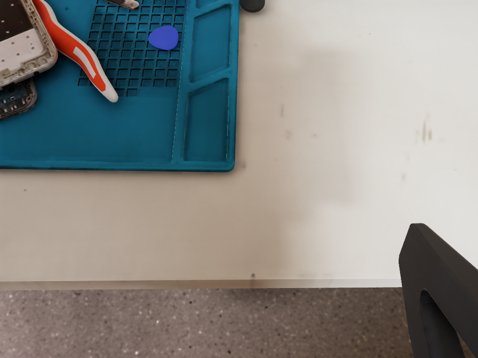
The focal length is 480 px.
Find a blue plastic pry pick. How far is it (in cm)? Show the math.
Pixel: (159, 38)
Opposite edges: (148, 37), (178, 37)
Span in the image = 178 - 148 = 30 px
Actual span ≈ 2.0 cm
Depth = focal length * actual span / span in the image = 480 * 2.0 / 30 = 32.0 cm
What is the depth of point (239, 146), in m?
0.29
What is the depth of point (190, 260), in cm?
25.6
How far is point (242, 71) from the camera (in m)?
0.31
